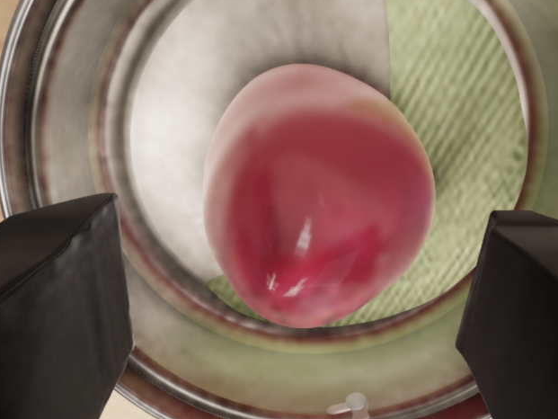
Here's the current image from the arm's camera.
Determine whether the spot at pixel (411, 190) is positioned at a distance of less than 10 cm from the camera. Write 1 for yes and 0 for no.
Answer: 1
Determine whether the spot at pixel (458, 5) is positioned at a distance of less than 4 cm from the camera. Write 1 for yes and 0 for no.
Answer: 0
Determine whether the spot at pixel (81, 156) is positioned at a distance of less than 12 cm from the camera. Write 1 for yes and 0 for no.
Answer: 1
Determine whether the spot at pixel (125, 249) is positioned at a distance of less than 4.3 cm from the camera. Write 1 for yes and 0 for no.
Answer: 0
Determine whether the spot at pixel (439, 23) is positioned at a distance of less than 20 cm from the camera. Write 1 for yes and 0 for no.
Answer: 1
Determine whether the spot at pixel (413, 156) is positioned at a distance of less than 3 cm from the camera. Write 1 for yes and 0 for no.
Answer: 0
